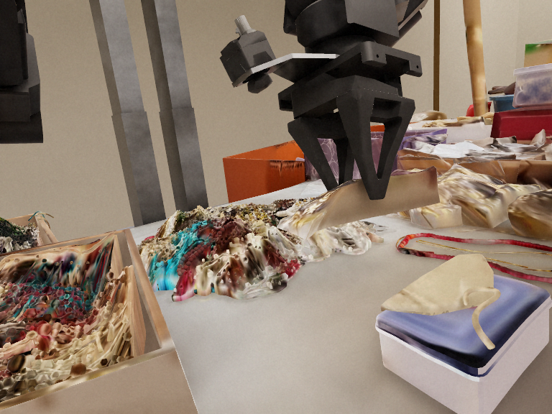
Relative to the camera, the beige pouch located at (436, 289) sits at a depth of 234mm.
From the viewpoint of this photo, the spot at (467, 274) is 243mm away.
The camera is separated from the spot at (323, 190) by 737mm.
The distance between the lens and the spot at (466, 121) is 796mm.
